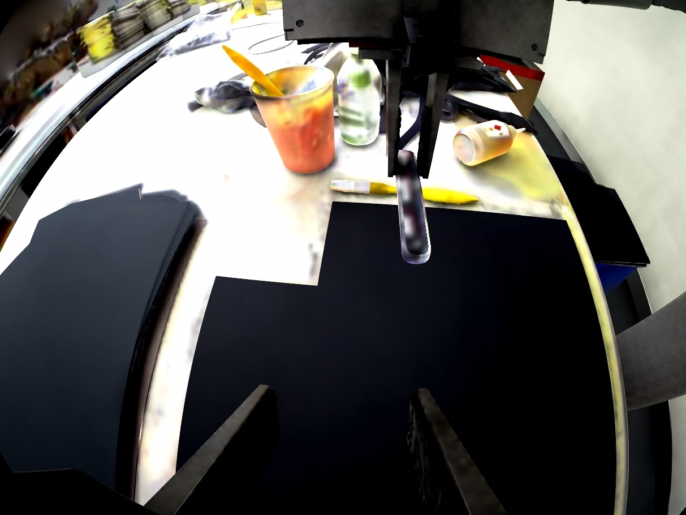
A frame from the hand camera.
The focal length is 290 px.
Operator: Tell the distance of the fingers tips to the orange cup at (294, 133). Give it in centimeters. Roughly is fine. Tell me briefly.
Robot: roughly 34 centimetres
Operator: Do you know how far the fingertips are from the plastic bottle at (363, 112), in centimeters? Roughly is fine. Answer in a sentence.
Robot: That's about 41 centimetres.
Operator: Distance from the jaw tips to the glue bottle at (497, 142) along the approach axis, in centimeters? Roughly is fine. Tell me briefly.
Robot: Roughly 30 centimetres ahead of the tips.
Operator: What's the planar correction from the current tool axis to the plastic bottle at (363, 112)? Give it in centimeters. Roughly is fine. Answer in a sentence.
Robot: It's 1 centimetre to the right and 27 centimetres up.
